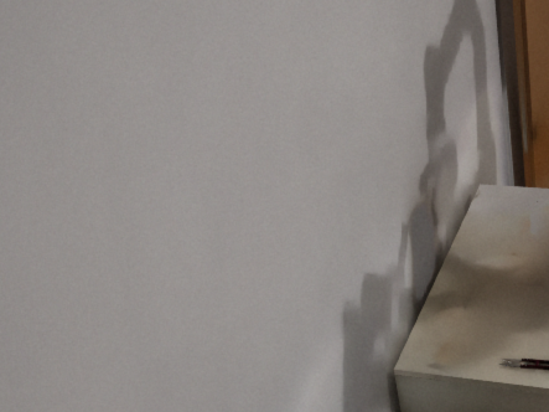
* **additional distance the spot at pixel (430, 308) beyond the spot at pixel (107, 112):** 1.12m
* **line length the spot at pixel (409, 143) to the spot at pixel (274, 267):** 0.69m
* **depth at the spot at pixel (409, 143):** 2.37m
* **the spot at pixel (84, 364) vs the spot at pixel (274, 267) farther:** The spot at pixel (274, 267)
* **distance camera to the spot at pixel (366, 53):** 2.10m
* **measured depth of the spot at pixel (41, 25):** 1.22m
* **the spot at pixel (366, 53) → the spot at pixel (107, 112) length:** 0.86m
